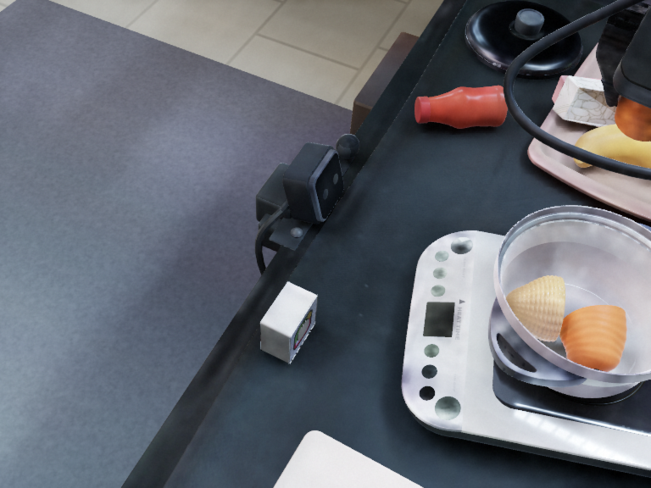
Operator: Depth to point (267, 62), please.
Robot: Roughly 1.850 meters
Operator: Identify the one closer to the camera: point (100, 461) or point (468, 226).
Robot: Point (468, 226)
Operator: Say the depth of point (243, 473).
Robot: Roughly 0.423 meters
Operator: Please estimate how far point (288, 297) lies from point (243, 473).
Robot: Roughly 0.111 meters
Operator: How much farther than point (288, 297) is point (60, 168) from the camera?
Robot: Roughly 1.118 meters
